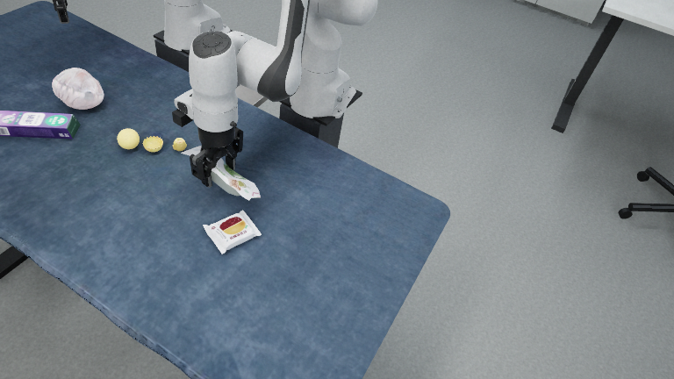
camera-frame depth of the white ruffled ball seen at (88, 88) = 1.26 m
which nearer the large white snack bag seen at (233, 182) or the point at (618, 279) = The large white snack bag seen at (233, 182)
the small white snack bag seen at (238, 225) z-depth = 1.09 m
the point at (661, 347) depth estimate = 1.95 m
